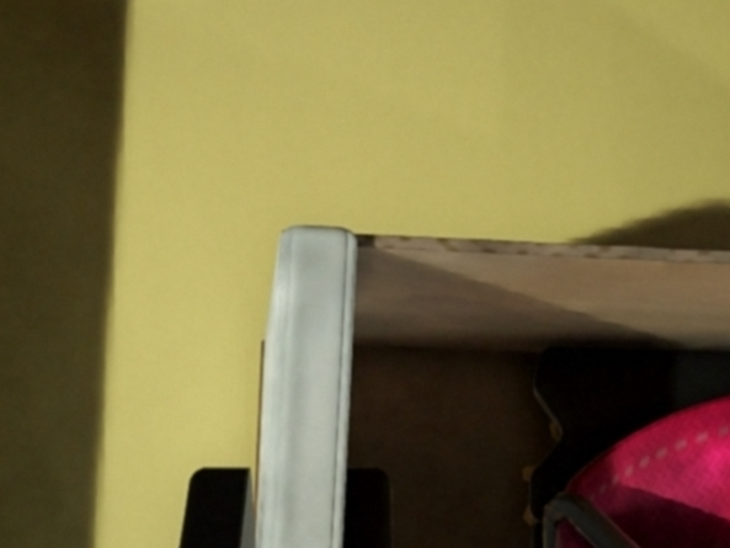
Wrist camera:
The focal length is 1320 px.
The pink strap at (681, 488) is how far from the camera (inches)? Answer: Roughly 6.9 inches.
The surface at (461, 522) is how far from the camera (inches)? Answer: Roughly 7.9 inches.
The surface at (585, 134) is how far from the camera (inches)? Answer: Roughly 8.5 inches.
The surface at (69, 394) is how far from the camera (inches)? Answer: Roughly 7.9 inches.
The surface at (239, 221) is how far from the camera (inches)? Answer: Roughly 8.2 inches.
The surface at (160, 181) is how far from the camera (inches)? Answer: Roughly 8.2 inches.
